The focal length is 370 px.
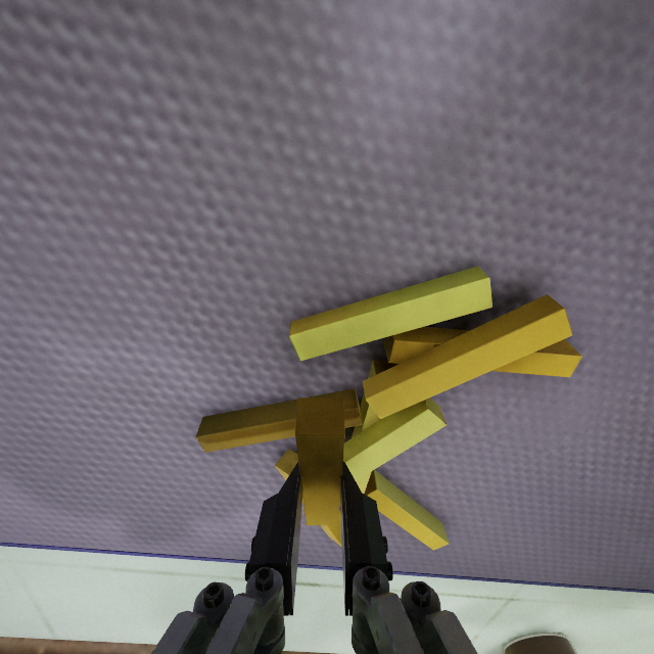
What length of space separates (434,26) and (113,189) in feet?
0.482

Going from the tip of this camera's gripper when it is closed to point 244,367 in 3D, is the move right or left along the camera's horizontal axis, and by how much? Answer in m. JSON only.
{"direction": "left", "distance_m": 0.047}

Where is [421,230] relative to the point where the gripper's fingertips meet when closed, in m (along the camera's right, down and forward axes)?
(0.048, -0.110, 0.008)

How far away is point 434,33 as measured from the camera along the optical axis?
13.7 cm

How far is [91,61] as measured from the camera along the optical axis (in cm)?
13.9

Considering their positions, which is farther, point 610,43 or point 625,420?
point 625,420

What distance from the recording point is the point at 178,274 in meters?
0.186

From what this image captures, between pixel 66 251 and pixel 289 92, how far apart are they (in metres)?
0.130

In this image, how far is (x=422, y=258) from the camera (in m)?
0.184

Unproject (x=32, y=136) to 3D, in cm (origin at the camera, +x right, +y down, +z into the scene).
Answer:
(-12.2, -7.9, 15.2)

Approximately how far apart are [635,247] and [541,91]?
0.095 m

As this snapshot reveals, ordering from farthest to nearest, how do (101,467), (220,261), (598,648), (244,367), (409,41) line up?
(598,648), (101,467), (244,367), (220,261), (409,41)

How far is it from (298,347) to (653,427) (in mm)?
256

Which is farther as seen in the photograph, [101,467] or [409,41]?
[101,467]

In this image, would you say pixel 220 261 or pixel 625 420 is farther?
pixel 625 420

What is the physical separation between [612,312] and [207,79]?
0.232 metres

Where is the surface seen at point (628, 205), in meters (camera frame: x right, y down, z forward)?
(0.143, -0.057, 0.172)

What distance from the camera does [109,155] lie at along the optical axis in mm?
156

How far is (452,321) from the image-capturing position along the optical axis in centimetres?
20.4

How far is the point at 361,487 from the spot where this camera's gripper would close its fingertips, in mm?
101

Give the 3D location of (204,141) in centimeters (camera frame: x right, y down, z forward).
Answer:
(-5.2, -7.8, 15.4)

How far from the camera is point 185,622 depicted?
0.083 metres

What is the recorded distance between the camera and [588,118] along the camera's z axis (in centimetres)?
15.3

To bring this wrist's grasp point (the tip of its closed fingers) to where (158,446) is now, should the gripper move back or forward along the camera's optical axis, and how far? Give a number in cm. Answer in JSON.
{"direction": "forward", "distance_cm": 8.4}

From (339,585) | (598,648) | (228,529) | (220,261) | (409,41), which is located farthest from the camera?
(598,648)

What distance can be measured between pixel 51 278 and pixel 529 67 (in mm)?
236

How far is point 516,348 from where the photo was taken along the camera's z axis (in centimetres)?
17.5
